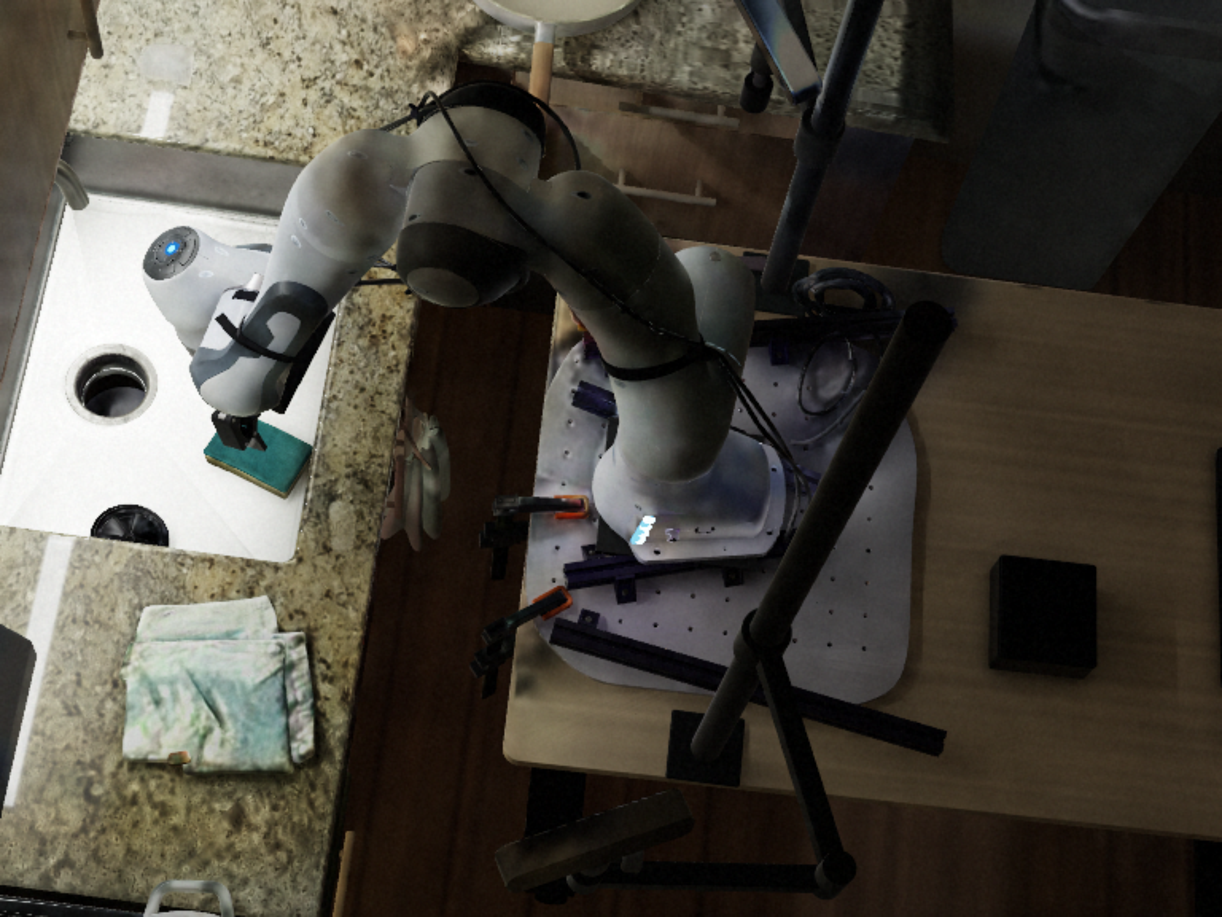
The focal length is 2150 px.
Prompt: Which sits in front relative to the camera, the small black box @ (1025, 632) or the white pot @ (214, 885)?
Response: The white pot sits closer.

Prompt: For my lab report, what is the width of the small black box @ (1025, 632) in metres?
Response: 0.12 m

